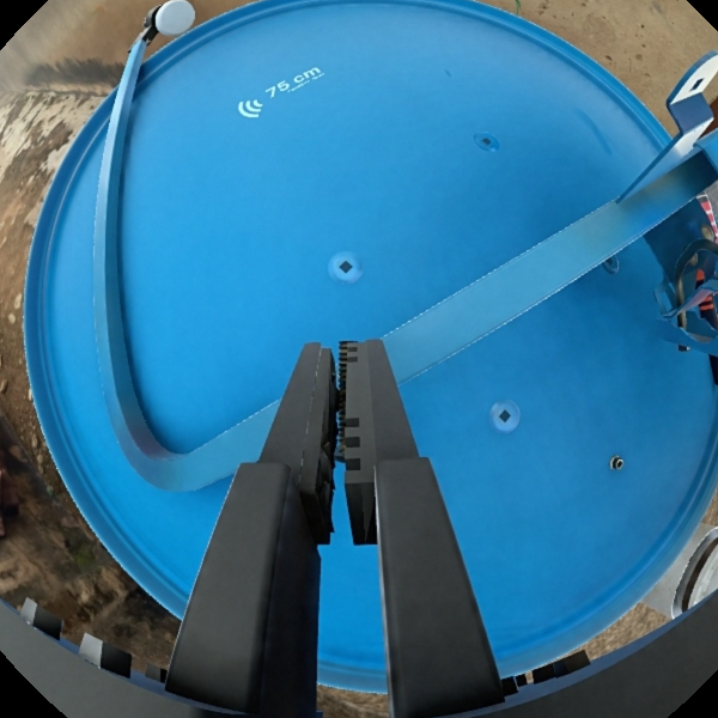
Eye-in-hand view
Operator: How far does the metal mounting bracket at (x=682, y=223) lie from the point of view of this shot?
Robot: 106 mm
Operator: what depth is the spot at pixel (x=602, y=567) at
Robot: 171 mm
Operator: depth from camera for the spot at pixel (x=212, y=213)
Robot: 177 mm
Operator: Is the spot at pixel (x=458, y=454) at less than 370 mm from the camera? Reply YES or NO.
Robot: YES
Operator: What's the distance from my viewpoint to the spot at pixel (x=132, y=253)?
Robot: 181 mm
